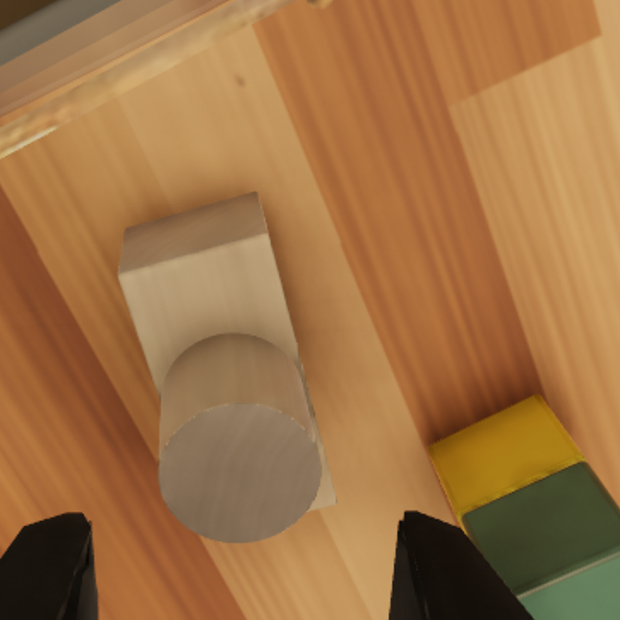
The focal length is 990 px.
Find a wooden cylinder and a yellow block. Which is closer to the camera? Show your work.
Wooden cylinder: at (211, 398), depth ≈ 16.6 cm
Yellow block: at (542, 451), depth ≈ 21.1 cm
Comparison: 16.6 < 21.1
Closer to the camera: wooden cylinder
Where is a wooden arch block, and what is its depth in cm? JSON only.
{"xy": [218, 276], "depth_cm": 18.4}
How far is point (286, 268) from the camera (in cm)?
21.3
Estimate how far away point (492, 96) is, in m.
0.20
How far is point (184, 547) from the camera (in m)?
0.25
